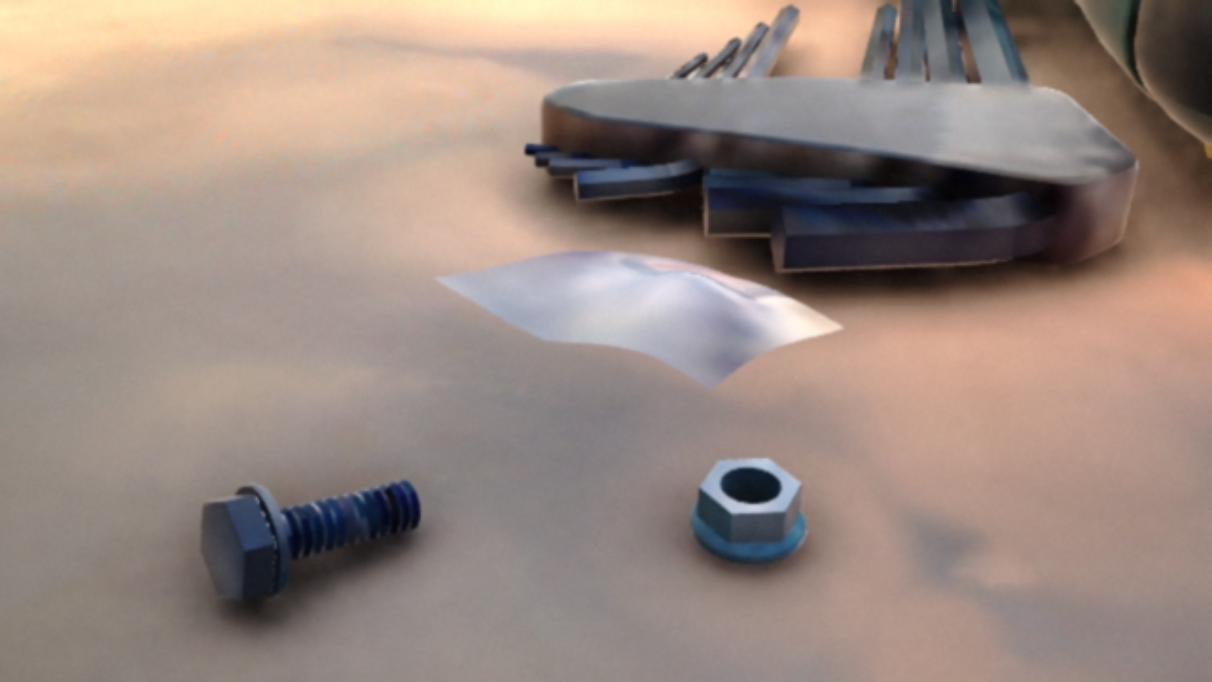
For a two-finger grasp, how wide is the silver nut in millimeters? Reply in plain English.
Just about 12 millimeters.
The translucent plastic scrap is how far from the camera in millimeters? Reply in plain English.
The camera is 168 millimeters from the translucent plastic scrap.
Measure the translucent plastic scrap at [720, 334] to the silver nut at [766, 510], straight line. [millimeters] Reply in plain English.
I get 39 millimeters.
